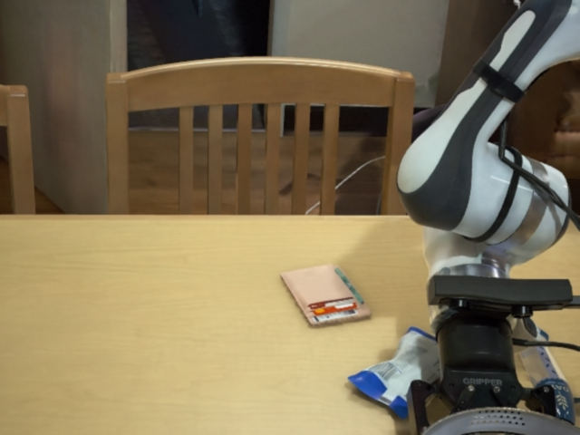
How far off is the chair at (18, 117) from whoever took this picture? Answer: 153cm
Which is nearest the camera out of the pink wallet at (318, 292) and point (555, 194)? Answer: point (555, 194)
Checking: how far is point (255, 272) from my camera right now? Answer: 133cm
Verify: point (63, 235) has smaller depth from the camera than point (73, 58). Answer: yes
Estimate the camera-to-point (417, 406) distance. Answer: 104cm
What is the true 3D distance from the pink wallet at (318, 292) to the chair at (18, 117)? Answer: 54cm
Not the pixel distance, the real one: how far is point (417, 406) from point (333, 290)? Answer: 27cm
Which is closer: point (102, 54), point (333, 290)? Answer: point (333, 290)
